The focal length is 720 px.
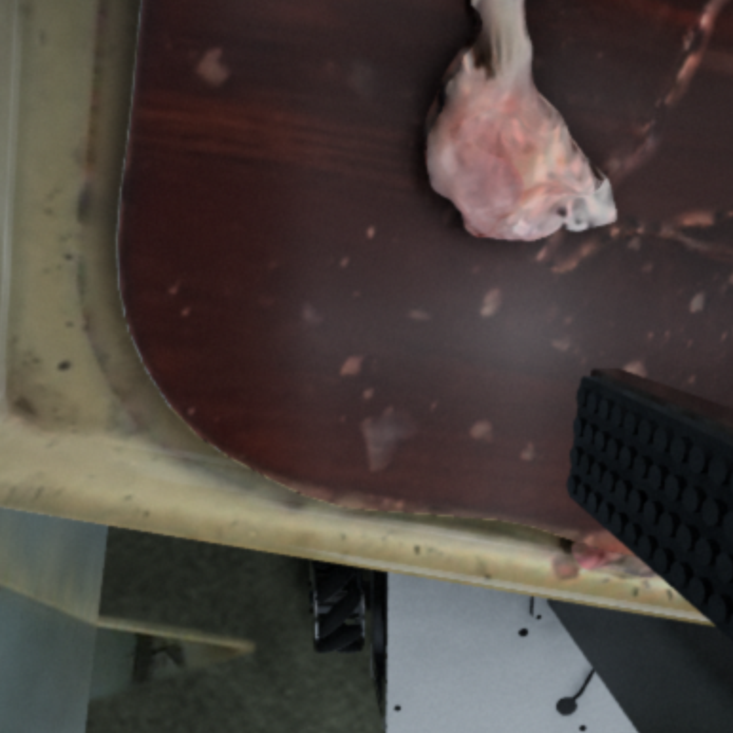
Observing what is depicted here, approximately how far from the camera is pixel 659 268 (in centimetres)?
26.5

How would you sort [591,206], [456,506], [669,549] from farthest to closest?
[456,506]
[591,206]
[669,549]

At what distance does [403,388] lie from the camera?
0.861ft

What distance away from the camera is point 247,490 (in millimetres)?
279

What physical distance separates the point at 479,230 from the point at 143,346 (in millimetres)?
118

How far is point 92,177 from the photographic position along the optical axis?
0.255 meters

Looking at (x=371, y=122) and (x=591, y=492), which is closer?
(x=591, y=492)

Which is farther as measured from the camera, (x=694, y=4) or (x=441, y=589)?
(x=441, y=589)

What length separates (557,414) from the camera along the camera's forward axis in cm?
27.2

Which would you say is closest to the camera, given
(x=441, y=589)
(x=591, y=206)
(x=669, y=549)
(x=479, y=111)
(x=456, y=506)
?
(x=669, y=549)

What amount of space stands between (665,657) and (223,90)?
63.7cm

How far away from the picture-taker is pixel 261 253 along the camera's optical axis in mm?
246

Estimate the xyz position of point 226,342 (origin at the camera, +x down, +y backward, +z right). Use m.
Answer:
(-0.008, -0.251, -0.049)

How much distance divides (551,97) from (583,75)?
11 mm

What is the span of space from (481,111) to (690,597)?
17.5 centimetres

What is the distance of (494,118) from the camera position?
0.760 feet

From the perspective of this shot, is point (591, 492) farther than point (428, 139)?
No

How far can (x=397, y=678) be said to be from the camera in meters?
0.963

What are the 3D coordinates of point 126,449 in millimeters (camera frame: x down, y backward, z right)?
(32, -274, -94)

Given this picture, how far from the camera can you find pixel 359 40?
23.8cm

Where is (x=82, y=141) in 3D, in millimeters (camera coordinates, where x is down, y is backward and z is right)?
(-78, -252, -100)

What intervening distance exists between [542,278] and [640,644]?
57.6cm

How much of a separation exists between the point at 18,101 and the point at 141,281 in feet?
0.248
